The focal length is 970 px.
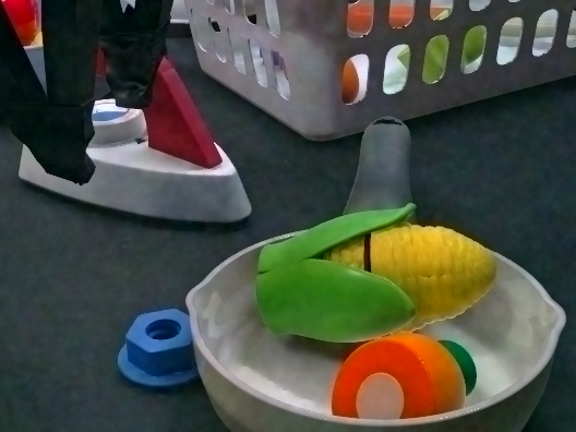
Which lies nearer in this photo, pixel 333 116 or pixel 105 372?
pixel 105 372

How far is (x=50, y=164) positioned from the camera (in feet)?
0.92

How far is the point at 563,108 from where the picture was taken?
0.55 m

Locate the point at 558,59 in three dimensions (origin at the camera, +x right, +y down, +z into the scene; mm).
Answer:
(154, -90, 569)

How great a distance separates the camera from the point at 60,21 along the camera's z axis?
0.24 m

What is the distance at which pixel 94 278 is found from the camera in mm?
402

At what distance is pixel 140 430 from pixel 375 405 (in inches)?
3.13

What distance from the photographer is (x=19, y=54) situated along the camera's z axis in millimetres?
264

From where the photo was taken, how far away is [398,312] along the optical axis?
32.0 centimetres

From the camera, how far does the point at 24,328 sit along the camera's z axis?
0.37 meters

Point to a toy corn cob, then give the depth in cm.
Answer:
(335, 292), 32.5 cm

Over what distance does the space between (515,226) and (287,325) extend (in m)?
0.14

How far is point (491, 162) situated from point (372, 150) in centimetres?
9.7

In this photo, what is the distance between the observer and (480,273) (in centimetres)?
32.7

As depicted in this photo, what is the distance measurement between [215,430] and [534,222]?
18.8cm

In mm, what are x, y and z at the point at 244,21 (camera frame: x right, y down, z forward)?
(-23, -106, 519)

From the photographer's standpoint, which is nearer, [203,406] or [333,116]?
[203,406]
